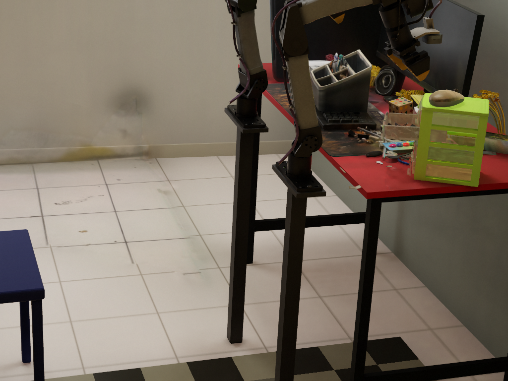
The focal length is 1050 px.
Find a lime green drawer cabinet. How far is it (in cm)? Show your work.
Pixel: (462, 119)
Edges: (382, 131), (484, 143)
Size in pixels = √((484 - 382)² + (143 - 131)²) = 103 px
Actual size ≈ 26.5 cm
Distance = focal length · actual size / size in pixels = 1050 · 26.5 / 103 = 270.1 cm
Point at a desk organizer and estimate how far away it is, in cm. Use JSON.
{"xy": [325, 86], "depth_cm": 318.0}
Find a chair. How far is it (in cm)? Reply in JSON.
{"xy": [19, 252], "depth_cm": 301.3}
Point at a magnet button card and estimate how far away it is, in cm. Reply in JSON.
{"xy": [395, 146], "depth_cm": 298.8}
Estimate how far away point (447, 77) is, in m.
3.138
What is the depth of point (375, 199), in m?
2.784
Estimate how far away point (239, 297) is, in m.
3.423
